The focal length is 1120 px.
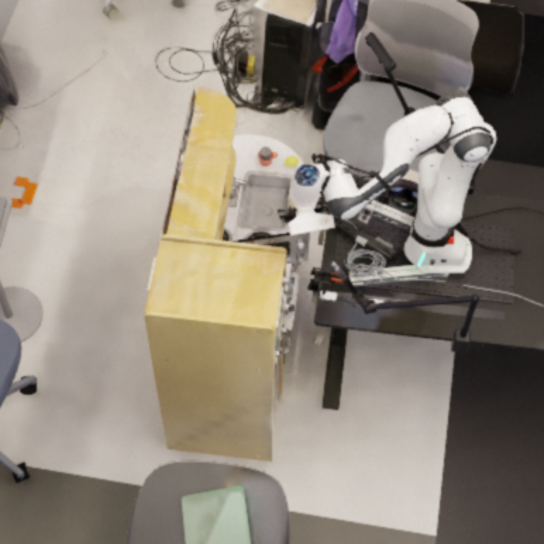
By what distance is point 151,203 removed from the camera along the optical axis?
4.695 m

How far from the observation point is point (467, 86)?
14.098 ft

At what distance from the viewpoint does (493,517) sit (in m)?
4.006

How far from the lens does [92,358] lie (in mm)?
4320

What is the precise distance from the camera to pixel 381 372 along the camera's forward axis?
4299 mm

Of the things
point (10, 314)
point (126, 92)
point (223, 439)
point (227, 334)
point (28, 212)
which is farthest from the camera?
point (126, 92)

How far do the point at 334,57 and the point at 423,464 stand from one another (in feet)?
5.376

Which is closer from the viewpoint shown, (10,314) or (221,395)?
(221,395)

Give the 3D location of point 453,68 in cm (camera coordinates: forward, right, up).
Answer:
(428.8, 69.9, 78.6)

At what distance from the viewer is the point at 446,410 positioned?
13.843ft

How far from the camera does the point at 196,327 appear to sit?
328.8 cm

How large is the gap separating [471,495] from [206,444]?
97.2cm

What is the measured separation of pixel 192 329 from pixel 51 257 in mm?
1435

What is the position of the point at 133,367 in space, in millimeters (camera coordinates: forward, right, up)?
(4303, -529, -362)

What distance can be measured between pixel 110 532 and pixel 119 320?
842mm

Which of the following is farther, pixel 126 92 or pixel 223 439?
pixel 126 92

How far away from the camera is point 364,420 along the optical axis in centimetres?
419.6
